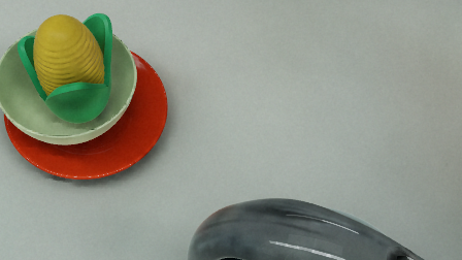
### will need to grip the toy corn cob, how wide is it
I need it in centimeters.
4.8

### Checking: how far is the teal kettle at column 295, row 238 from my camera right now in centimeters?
30.8

